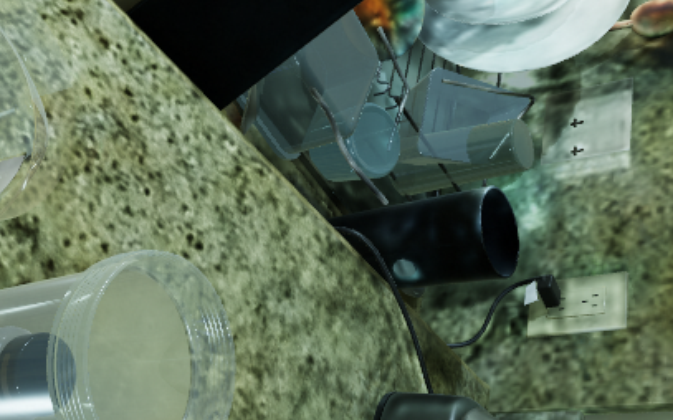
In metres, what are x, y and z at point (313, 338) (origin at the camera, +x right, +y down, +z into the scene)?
(-0.020, 0.109, 0.915)

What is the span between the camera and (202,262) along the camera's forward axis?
31.71 inches

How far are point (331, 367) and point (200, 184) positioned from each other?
218 mm

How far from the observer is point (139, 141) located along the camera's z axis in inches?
30.13

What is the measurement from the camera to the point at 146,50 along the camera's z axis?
2.578 ft

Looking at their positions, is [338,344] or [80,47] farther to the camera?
[338,344]

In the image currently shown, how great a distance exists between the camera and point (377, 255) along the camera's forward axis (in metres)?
1.023

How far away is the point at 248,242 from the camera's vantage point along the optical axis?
858mm

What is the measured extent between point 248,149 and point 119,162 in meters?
0.155

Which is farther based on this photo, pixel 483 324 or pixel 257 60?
pixel 483 324

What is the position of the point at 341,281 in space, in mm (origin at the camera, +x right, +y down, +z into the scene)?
(4, 65, 967)

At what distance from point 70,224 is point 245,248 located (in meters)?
0.187

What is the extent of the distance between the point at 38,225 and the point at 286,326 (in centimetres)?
27.1

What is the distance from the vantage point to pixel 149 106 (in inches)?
30.70

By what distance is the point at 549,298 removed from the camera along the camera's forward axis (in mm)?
1194

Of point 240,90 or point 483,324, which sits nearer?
point 240,90

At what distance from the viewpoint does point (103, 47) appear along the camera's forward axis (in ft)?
2.451
